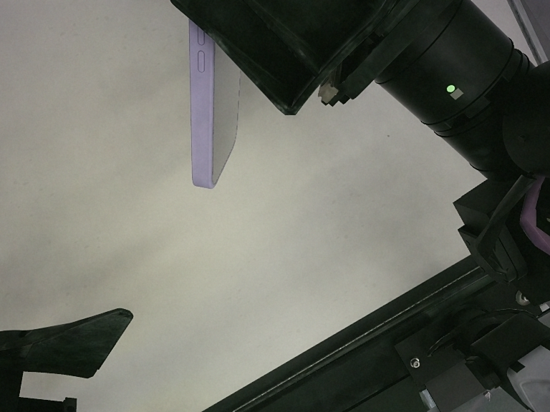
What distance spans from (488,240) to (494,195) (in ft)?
0.091

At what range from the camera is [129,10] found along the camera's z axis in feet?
1.641

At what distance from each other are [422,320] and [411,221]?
14.1 cm

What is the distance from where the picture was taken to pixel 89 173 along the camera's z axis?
514 mm

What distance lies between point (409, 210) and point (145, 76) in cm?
39.0

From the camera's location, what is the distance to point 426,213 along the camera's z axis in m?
0.571

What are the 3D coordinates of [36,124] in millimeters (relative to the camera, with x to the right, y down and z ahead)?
(-302, -104, 501)

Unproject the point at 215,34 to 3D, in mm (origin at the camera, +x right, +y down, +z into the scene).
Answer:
(-28, -80, 190)

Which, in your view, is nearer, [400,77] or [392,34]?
[392,34]

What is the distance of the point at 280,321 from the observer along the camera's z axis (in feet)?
1.848

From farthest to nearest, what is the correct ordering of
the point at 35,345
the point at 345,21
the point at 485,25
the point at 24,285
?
the point at 24,285 → the point at 35,345 → the point at 485,25 → the point at 345,21

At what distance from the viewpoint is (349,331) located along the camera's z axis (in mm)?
585

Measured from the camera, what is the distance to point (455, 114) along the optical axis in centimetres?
21.7

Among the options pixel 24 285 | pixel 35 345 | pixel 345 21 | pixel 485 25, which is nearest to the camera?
pixel 345 21

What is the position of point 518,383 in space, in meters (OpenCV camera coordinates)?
(0.237, 0.173, 0.414)

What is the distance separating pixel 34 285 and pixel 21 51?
0.980 feet

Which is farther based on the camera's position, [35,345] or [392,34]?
[35,345]

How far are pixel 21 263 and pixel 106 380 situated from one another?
0.193 metres

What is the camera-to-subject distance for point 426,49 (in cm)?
19.8

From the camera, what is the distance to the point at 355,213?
0.560m

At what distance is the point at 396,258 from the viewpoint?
1.879 feet

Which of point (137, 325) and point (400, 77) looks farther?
point (137, 325)
